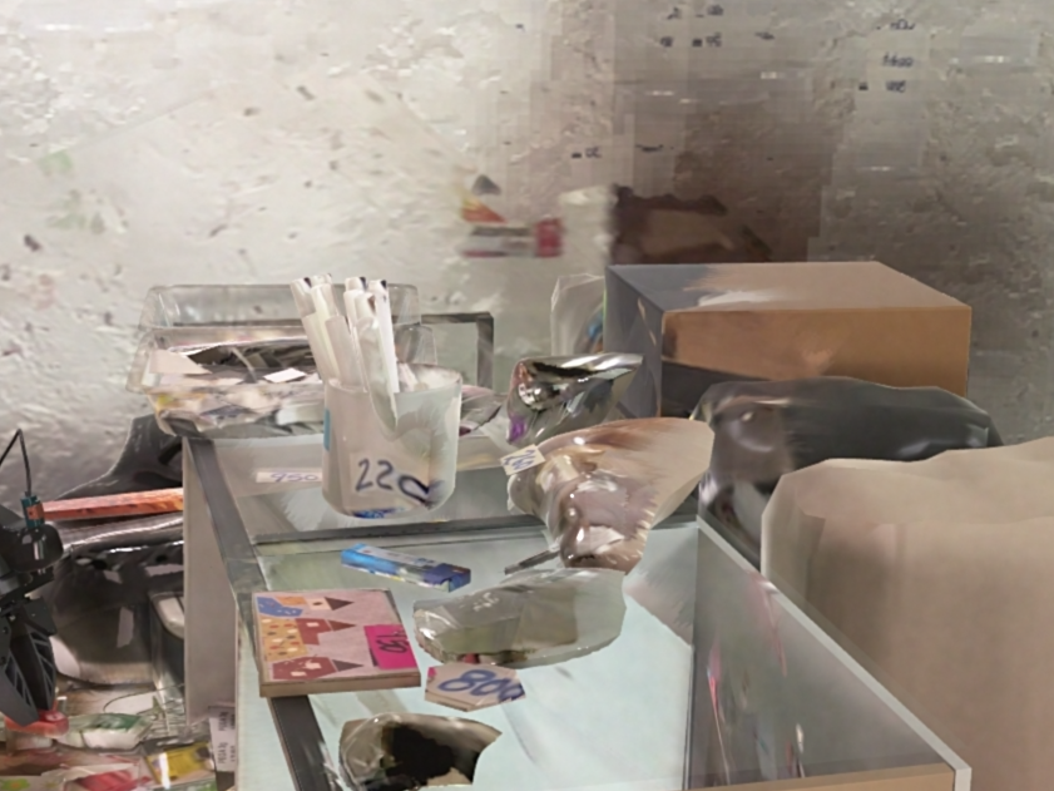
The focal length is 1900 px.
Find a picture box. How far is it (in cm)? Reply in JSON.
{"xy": [295, 641], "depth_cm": 92.7}
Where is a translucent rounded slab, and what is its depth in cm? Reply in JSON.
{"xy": [583, 617], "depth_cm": 95.2}
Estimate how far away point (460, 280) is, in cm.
218.5
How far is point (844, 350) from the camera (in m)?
1.556
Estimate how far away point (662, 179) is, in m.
2.224
